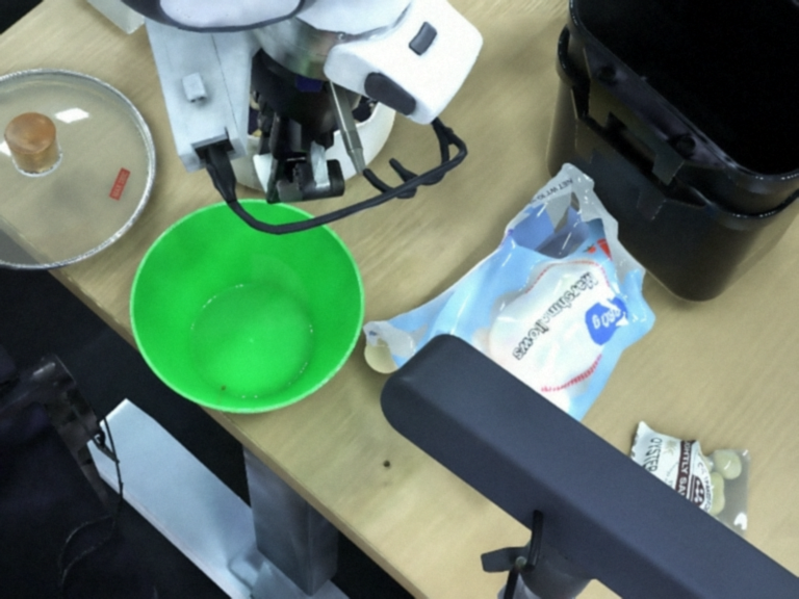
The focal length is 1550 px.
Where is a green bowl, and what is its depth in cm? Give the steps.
Pixel: (258, 343)
Endpoints: (132, 285), (357, 336)
Span in the image = √((357 − 132)² + (336 − 285)²) = 231 px
True span ≈ 15.6 cm
Distance from the camera = focal length × true span ÷ span in the image = 1550 × 15.6 ÷ 231 = 104.7 cm
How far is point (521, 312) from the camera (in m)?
1.04
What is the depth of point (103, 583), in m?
1.05
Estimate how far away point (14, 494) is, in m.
1.08
